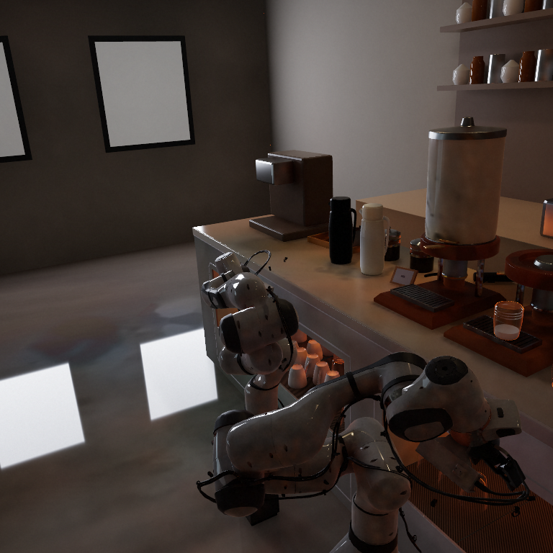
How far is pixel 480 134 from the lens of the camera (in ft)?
4.83

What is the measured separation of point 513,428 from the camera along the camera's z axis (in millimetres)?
942

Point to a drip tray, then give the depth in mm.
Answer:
(416, 291), 1686 mm

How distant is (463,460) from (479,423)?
3.15 inches

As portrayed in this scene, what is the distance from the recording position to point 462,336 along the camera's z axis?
1.42 meters

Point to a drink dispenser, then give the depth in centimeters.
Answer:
(451, 209), 156.4 centimeters

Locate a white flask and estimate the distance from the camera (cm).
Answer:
(374, 242), 192.2 cm

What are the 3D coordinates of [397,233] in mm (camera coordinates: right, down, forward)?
(481, -171, 2101)

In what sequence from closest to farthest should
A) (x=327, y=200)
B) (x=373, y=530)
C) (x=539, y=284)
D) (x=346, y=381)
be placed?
(x=346, y=381)
(x=373, y=530)
(x=539, y=284)
(x=327, y=200)

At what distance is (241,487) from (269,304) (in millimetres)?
510

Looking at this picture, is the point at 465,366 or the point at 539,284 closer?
the point at 465,366

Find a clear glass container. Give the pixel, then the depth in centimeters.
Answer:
(504, 309), 131.4 centimeters

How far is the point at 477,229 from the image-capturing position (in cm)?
156.7

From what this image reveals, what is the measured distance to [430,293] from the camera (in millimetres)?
1668

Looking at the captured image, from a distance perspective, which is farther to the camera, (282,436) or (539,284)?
(539,284)

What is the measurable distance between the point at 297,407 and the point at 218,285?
793 millimetres

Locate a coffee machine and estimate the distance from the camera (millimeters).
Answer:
(298, 178), 2514 millimeters

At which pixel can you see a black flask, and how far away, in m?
(338, 219), 2.058 m

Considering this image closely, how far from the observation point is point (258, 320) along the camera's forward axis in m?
1.38

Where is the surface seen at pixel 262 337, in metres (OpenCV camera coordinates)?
(-0.037, 0.160, 1.385)

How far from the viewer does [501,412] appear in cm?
96.5

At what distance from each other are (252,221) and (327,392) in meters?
1.78

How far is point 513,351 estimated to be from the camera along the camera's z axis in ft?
4.31
